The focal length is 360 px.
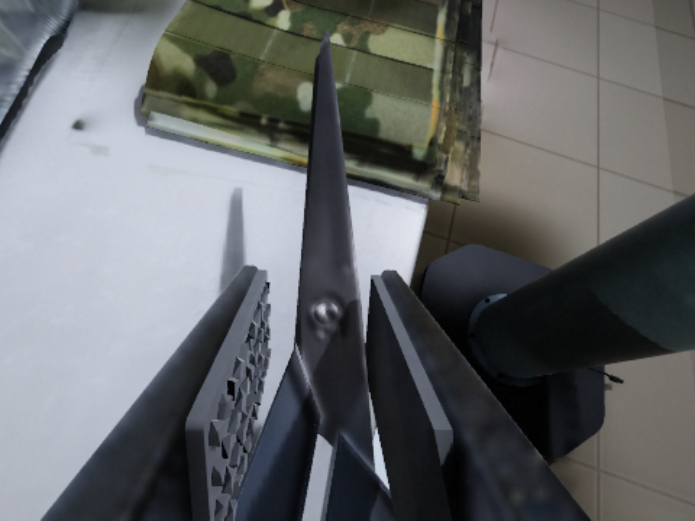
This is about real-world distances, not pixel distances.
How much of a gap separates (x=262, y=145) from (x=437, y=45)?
0.102 m

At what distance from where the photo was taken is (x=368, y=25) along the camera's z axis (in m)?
0.180

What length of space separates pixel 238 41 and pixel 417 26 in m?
0.090

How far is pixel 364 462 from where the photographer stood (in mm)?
75

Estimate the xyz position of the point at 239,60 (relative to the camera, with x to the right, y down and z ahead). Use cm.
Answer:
(-4.8, -8.8, 15.5)

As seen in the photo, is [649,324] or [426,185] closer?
[426,185]

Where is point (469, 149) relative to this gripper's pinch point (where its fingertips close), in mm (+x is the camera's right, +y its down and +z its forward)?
(64, -66, 87)

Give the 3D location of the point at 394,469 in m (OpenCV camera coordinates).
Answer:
(0.007, 0.032, 0.056)

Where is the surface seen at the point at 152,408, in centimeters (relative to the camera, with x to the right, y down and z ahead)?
(-2.1, 1.6, 3.7)

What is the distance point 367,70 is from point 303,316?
0.426ft

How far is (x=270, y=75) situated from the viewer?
0.155m

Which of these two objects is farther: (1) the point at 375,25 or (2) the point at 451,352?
(1) the point at 375,25

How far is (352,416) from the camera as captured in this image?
8.0cm

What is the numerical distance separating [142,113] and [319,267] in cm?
11.9

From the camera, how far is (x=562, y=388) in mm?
852

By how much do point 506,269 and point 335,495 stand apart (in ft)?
3.173

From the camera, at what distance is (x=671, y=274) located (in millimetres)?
451

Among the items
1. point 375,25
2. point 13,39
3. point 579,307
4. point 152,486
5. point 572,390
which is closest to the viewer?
point 152,486

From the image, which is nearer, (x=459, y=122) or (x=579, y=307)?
(x=459, y=122)

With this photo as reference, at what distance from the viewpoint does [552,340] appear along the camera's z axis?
0.645 meters

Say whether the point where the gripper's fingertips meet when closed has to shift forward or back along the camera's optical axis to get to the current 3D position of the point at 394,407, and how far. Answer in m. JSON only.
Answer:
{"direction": "back", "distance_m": 0.031}

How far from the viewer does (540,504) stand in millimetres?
31

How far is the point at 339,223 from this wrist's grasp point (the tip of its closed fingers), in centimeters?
2.5

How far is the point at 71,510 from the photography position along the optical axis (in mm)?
26

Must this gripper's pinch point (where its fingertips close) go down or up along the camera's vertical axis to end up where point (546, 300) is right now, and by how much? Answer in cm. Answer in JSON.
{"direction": "down", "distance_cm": 5.3}

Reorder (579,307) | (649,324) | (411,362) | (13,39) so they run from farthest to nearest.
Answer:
1. (579,307)
2. (649,324)
3. (13,39)
4. (411,362)

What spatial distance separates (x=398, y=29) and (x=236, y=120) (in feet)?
0.315
